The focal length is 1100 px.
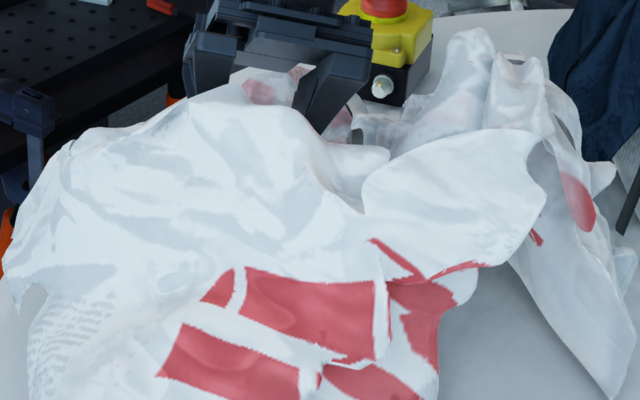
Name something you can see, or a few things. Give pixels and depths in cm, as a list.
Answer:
- white bag (138, 305): 53.6 cm

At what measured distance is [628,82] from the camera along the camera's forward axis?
736mm

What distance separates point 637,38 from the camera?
0.73 m

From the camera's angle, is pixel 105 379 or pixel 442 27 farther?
pixel 442 27

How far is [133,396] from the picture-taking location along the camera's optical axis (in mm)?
499

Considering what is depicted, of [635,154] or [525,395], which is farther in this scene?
[635,154]

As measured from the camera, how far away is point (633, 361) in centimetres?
65.0

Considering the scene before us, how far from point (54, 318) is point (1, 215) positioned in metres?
0.49

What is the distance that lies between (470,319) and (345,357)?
0.20 metres

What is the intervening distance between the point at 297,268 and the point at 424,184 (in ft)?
0.23

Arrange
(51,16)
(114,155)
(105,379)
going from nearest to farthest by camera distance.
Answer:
1. (105,379)
2. (114,155)
3. (51,16)

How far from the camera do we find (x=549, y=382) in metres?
0.63

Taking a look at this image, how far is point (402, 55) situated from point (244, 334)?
417mm

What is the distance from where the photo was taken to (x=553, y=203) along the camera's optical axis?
1.890 feet

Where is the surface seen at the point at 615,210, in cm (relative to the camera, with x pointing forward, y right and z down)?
(78.4, 21.0, 0.7)

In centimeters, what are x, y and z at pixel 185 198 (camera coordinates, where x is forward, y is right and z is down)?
(53.1, -6.5, -0.1)

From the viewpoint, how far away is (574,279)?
582mm

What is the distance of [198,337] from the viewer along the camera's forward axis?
19.90 inches
